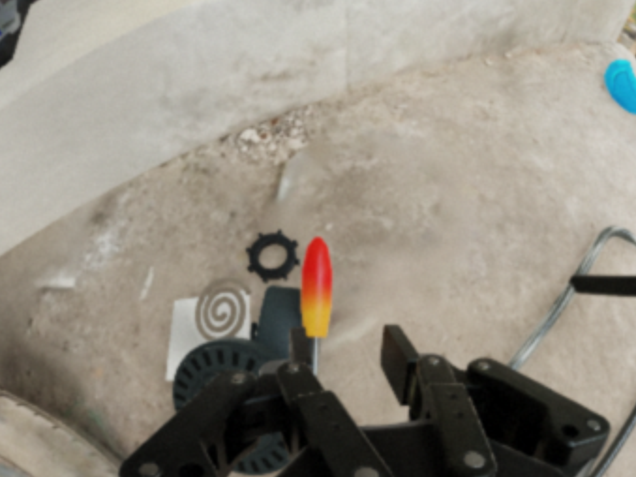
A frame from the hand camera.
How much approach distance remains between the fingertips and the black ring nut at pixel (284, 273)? 0.180 metres
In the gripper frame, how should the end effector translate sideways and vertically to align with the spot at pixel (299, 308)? left: 0.013 metres, then down: 0.026 metres
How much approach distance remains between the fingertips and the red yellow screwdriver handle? 0.109 metres
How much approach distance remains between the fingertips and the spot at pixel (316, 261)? 0.116 metres
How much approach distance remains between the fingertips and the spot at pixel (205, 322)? 0.147 metres
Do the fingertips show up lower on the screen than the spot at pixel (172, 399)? no
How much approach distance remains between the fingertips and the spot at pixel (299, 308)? 0.119 metres
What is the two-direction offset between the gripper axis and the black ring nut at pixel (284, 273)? left: 0.024 metres, then down: 0.013 metres
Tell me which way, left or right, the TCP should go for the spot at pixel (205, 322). left
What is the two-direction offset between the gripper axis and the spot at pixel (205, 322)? left: 0.094 metres, then down: 0.047 metres
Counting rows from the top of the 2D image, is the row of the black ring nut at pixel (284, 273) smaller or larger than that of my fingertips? smaller
